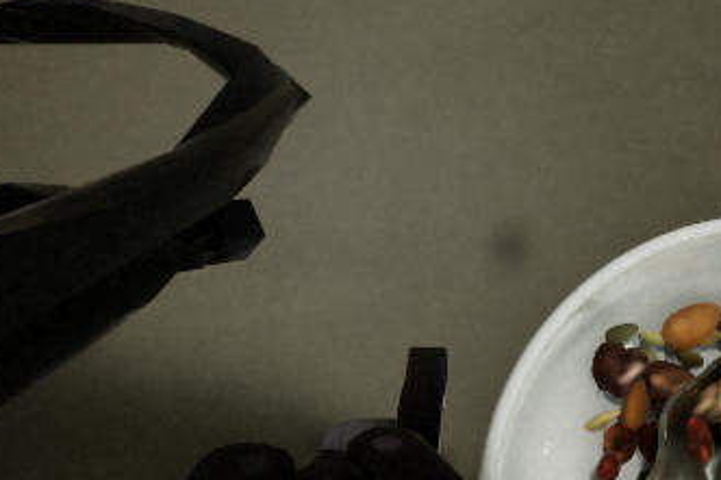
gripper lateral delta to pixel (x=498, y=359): Left by 1.9 centimeters.
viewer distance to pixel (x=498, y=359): 28.5 centimeters.
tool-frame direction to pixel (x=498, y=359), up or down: Down.
